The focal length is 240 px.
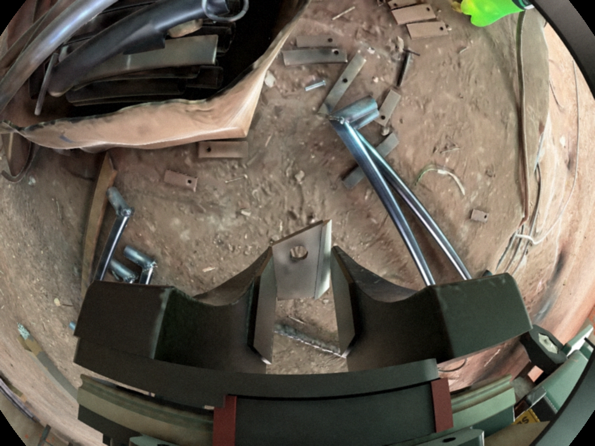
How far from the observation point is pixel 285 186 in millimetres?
305

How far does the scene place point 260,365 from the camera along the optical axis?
0.314 ft

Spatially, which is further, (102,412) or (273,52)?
(273,52)

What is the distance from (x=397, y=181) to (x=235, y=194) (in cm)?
20.9

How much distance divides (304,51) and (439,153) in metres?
0.232

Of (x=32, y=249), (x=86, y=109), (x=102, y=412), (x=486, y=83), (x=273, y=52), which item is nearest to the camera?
(x=102, y=412)

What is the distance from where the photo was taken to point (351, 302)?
8.2 cm

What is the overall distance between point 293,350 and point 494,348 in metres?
1.398

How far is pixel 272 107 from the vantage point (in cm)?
26.8

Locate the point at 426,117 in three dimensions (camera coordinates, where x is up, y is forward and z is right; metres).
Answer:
(0.146, 0.280, 0.178)

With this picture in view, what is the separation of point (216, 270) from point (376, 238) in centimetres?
24.2

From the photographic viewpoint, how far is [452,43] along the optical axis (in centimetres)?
23.9

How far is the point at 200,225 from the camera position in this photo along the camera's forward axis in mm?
317

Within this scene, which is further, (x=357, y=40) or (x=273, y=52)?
(x=357, y=40)

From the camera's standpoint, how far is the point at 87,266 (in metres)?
0.318

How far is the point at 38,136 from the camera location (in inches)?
4.78

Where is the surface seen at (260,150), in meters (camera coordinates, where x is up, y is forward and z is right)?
(0.089, 0.285, -0.046)
